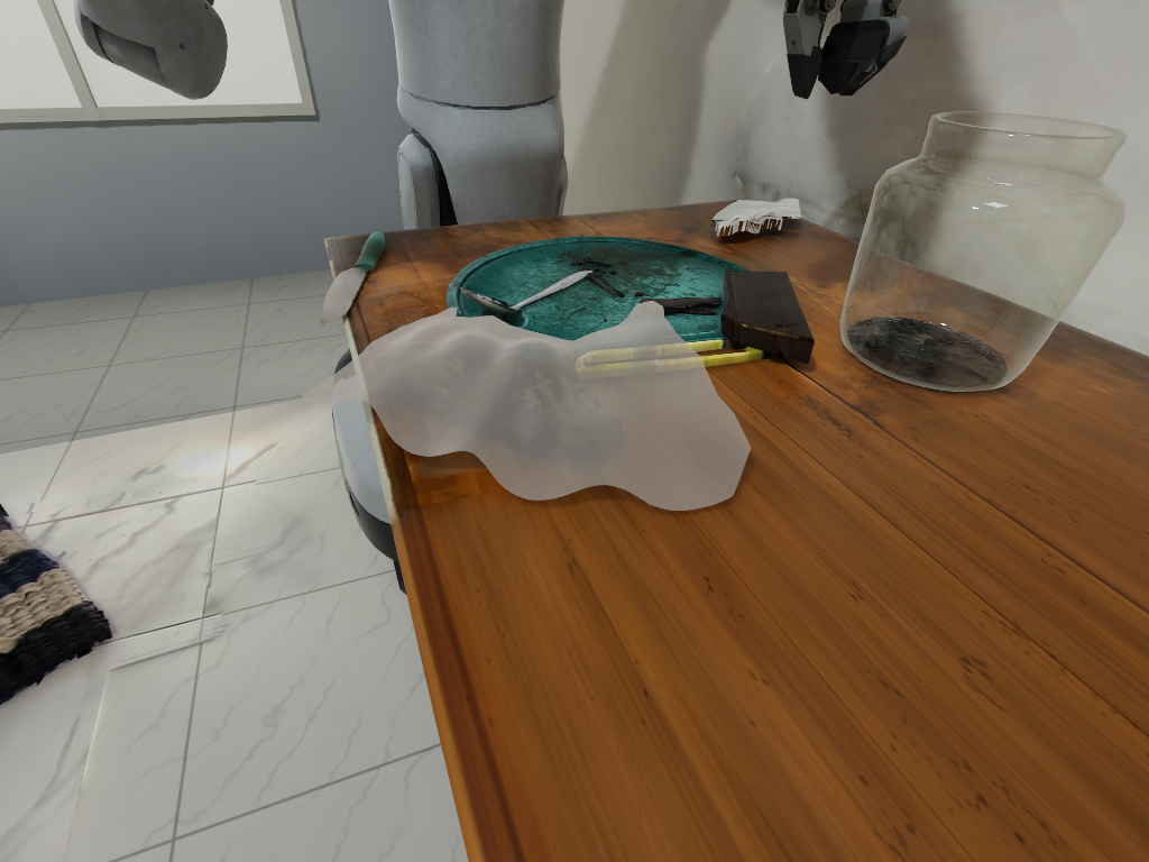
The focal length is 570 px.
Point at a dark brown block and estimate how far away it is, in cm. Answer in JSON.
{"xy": [775, 319], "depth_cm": 44.5}
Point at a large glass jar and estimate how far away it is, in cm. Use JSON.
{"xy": [1012, 244], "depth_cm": 34.0}
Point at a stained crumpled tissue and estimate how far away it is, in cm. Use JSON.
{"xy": [724, 229], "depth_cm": 66.7}
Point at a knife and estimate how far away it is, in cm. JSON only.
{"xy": [337, 305], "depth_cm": 50.5}
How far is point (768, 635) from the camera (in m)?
0.248
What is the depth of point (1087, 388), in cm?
42.9
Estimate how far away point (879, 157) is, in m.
0.702
